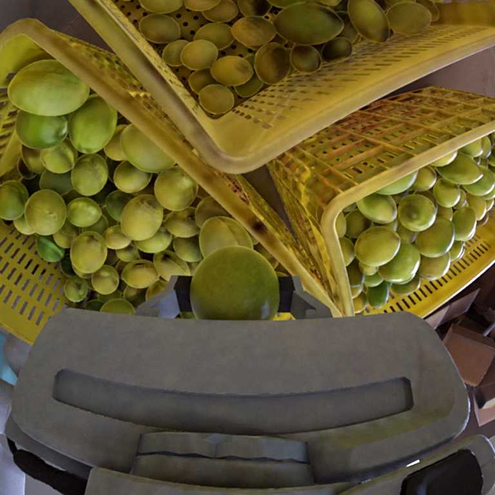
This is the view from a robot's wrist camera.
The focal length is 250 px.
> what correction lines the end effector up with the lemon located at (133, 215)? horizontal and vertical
It needs 123 mm left and 1 mm up.
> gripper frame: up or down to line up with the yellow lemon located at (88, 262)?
Move down.
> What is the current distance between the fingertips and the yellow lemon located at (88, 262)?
Close to 232 mm.
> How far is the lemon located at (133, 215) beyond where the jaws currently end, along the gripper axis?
Estimated 119 mm.
